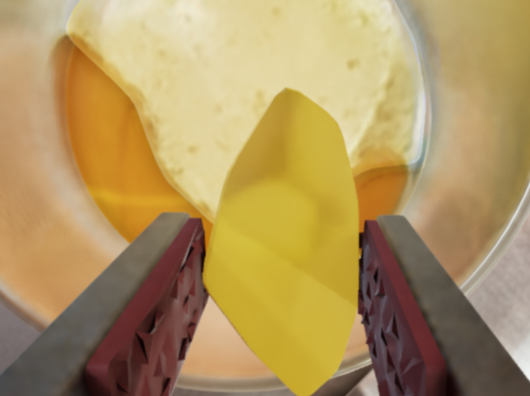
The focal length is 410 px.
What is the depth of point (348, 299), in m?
0.076
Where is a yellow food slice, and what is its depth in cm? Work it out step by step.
Pixel: (279, 213)
Edges: (213, 222), (359, 258)
Size in pixels = sqrt((359 - 213)**2 + (258 - 222)**2) = 150 px
Physical size ~ 2.6 cm
Depth = focal length * physical size / size in pixels = 410 * 2.6 / 150 = 7.1 cm
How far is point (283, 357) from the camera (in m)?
0.080
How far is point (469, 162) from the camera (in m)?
0.185
